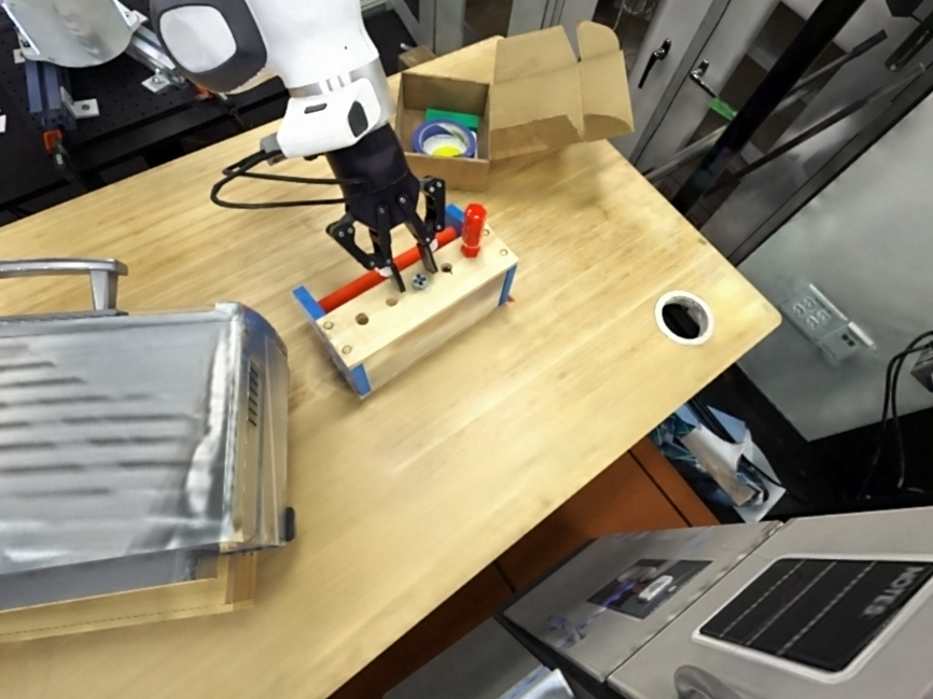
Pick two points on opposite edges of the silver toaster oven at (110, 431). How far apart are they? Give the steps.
Physical size ≈ 27.3 cm
Endpoints: (103, 258), (118, 593)
Size in pixels = sqrt((118 - 103)^2 + (593 - 258)^2) = 335 px
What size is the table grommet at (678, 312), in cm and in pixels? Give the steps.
Physical size ≈ 9.3 cm
Endpoints: (662, 296), (706, 340)
Size in pixels = sqrt((706 - 662)^2 + (340 - 296)^2) = 62 px
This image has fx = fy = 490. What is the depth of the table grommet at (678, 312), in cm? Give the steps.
Distance from the camera = focal length * physical size / size in pixels = 490 * 9.3 / 62 = 73.5 cm
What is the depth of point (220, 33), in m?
0.389
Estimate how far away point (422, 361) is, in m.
0.681
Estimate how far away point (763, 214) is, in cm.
131.0
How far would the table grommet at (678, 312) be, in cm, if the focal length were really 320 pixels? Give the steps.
Distance from the camera = focal length * physical size / size in pixels = 320 * 9.3 / 62 = 48.0 cm
